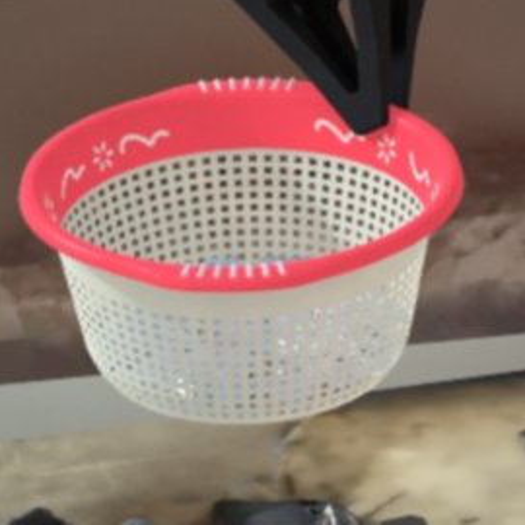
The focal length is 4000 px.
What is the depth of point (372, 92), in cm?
148.1
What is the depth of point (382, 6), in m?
1.477
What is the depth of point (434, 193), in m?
1.448
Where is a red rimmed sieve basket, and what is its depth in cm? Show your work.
Pixel: (222, 107)
Edges: (56, 250), (425, 250)
Size in pixels = 425 - 56 = 369 px
True size ≈ 13.2 cm
Depth = focal length * true size / size in pixels = 4000 * 13.2 / 369 = 143.1 cm
